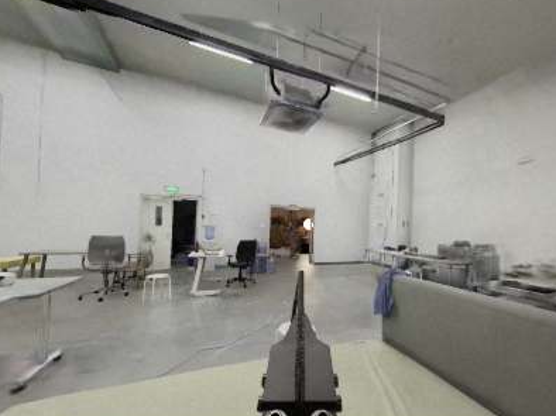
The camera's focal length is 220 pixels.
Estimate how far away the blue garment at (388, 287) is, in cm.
156.6
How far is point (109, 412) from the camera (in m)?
0.943
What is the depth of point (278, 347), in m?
0.105
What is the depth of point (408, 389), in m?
1.146
